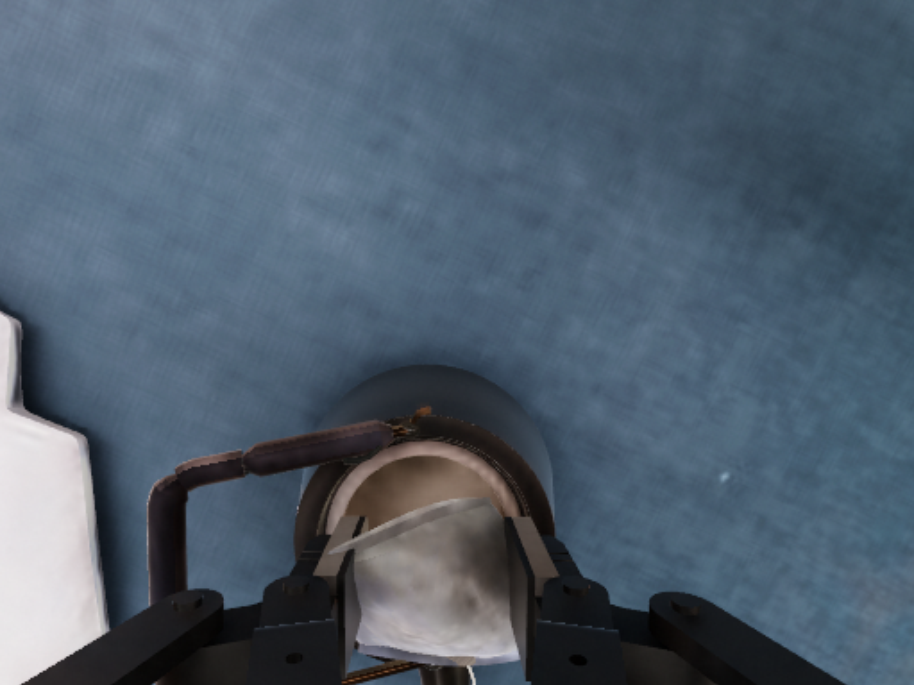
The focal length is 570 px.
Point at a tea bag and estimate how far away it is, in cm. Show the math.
Location: (458, 591)
Edge pixels: (357, 595), (507, 577)
Size in the image = sqrt((507 - 357)**2 + (595 - 577)**2) = 151 px
True size ~ 3.7 cm
Distance from the camera = focal length * true size / size in the image = 570 * 3.7 / 151 = 14.0 cm
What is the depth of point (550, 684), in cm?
7.3
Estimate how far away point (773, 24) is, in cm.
21.1
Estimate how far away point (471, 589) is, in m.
0.14
